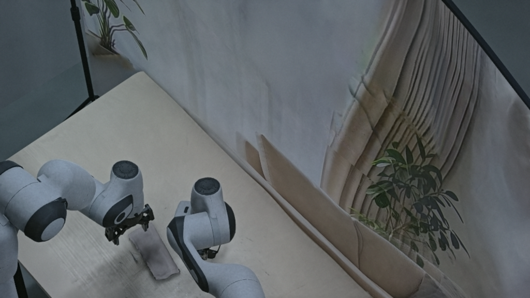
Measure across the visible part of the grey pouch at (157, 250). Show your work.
Physical size ≈ 7.4 cm
Opposite edges: (143, 259), (165, 246)
Size in the image = √((165 - 143)² + (259 - 246)²) = 26 px
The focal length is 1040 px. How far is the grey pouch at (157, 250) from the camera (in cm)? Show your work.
Distance from the camera = focal length × physical size / size in the image = 1040 × 7.4 / 26 = 296.0 cm
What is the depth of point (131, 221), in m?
2.875
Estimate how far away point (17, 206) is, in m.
2.325
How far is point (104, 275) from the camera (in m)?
3.014
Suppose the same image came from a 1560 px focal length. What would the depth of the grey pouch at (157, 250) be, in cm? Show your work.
Distance from the camera = focal length × physical size / size in the image = 1560 × 7.4 / 26 = 444.0 cm
